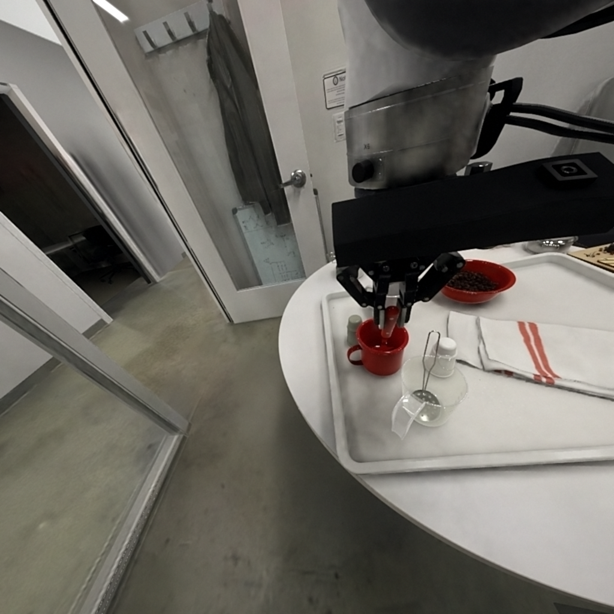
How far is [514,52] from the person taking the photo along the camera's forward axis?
3.226 ft

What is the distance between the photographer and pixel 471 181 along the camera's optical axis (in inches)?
4.21

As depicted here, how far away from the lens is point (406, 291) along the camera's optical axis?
0.738 ft

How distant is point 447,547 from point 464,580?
0.221 feet

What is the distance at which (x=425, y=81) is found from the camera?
106 mm

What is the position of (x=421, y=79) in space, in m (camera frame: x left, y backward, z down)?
(-0.059, -0.106, -0.118)

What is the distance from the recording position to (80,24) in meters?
0.869

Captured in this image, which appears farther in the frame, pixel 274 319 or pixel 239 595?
pixel 274 319

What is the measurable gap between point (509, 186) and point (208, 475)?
1.366 meters

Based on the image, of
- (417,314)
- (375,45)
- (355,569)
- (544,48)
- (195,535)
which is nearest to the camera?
(375,45)

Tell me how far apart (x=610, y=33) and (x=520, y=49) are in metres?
0.383

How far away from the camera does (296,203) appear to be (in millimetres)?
1287

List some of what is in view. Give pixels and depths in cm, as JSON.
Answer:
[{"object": "red utensil", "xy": [393, 310], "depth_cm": 25.2}, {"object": "metal slotted spoon", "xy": [434, 398], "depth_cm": 33.1}, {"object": "white towel", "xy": [586, 369], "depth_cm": 32.4}, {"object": "red bowl", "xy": [499, 276], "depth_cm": 50.1}]

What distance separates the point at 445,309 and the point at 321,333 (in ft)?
1.027

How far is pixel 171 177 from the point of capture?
1204 millimetres

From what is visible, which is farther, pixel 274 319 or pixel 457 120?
pixel 274 319

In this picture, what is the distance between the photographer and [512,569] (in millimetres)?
212

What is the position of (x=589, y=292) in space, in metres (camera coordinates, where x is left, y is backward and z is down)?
(-0.628, -0.457, -0.033)
